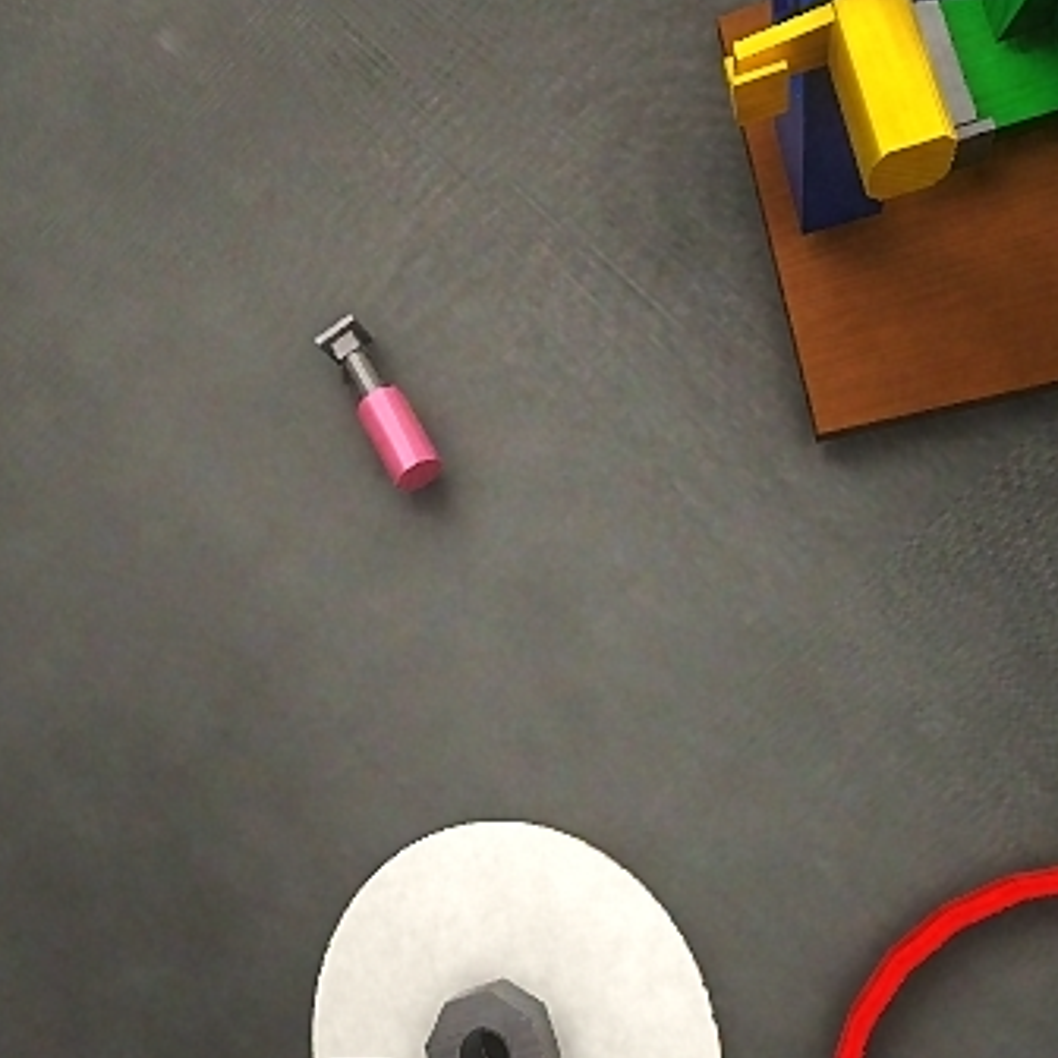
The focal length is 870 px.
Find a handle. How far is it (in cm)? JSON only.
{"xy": [385, 417], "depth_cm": 25.2}
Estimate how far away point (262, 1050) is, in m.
0.237
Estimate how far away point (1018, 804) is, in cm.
19.3
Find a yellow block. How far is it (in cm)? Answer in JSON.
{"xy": [889, 140], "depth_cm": 15.1}
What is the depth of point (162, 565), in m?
0.285
